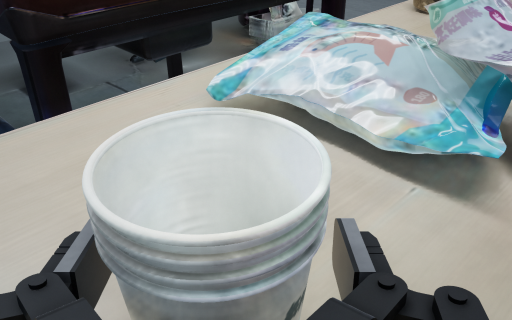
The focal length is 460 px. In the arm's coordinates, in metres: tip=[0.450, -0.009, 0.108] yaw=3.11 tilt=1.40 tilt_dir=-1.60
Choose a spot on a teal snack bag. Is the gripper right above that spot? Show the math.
Teal snack bag: at (375, 95)
Spot straight below the gripper: (226, 281)
Offset right in the picture ≈ 0.098 m
Offset up in the picture ≈ 0.164 m
Picture right, in the arm's axes = (cos(yaw), sin(yaw)) = (cos(3.11), sin(3.11)) = (-1.000, 0.032)
Picture up, in the arm's axes = (-sin(yaw), cos(yaw)) = (-0.032, -1.000)
Move = offset right * picture right + offset up * picture up = 0.098 * (-1.000, 0.032) + 0.164 * (-0.032, -1.000) = (-0.103, -0.161) m
Target = tip + move = (0.450, -0.009) + (-0.103, -0.161) = (0.347, -0.170) m
Length of the move = sqrt((-0.103)^2 + (-0.161)^2) = 0.191 m
Lined up (within 0.02 m)? 0.191 >= 0.02, so no
